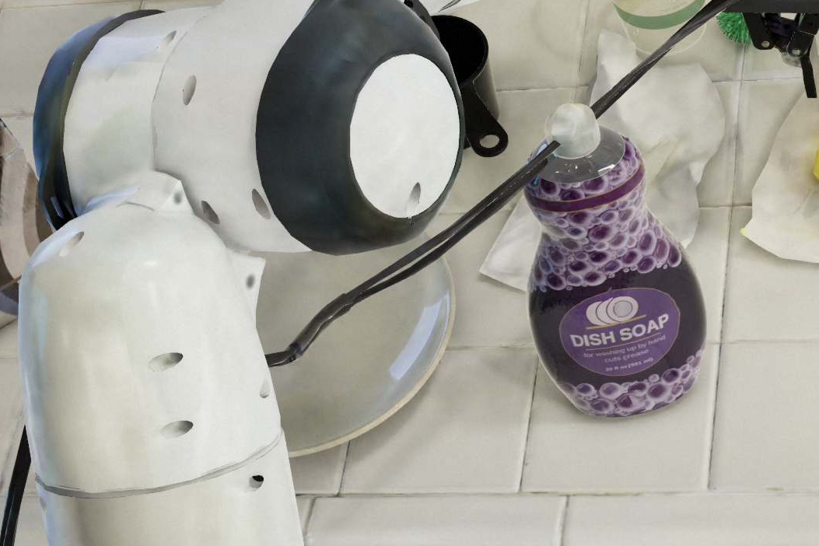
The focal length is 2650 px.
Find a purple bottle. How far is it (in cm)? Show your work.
Pixel: (628, 350)
Edges: (527, 315), (679, 242)
Size in pixels = sqrt((679 - 527)^2 + (315 - 242)^2) = 169 px
Actual size: about 9.7 cm
Depth = focal length * actual size / size in pixels = 2650 * 9.7 / 169 = 152.1 cm
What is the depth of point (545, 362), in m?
1.555
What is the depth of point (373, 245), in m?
1.119
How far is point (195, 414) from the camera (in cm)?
110.4
